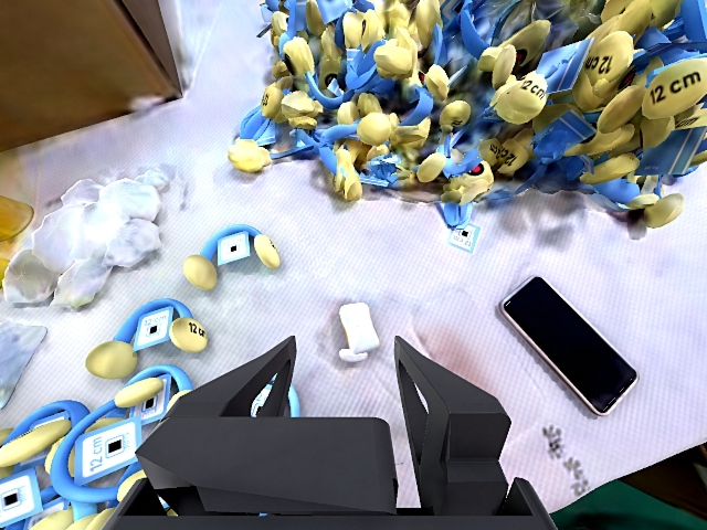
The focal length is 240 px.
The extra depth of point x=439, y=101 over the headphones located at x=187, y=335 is 53 millimetres.
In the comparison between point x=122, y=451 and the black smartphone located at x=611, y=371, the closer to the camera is point x=122, y=451.
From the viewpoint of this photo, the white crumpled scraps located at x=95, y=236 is 310 millimetres away.
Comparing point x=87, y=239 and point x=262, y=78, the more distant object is point x=262, y=78.
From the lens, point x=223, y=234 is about 331 millimetres away.
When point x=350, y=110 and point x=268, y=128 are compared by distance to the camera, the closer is point x=350, y=110.
